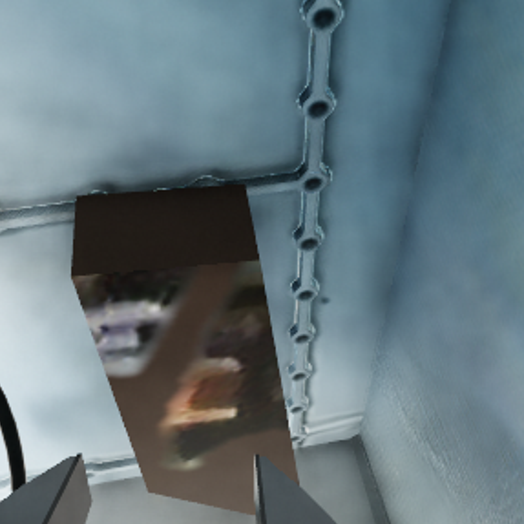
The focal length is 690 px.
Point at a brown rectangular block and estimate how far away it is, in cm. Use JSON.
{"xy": [210, 322], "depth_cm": 13.3}
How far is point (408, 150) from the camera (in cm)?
14.4
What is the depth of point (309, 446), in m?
0.23
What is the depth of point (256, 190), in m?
0.14
